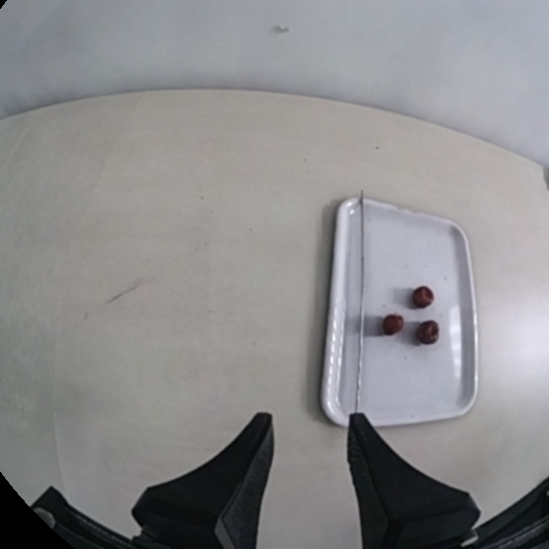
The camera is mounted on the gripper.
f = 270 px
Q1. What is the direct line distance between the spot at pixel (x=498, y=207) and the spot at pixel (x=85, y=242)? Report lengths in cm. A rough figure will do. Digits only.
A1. 64

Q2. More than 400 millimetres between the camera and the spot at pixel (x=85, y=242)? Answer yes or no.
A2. No.

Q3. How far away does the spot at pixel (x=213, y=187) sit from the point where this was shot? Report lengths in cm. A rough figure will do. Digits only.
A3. 31

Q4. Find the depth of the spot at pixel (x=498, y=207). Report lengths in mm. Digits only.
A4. 346

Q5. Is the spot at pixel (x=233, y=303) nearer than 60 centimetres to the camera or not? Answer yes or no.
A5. Yes.

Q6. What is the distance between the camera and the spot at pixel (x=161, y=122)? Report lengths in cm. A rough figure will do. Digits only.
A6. 34

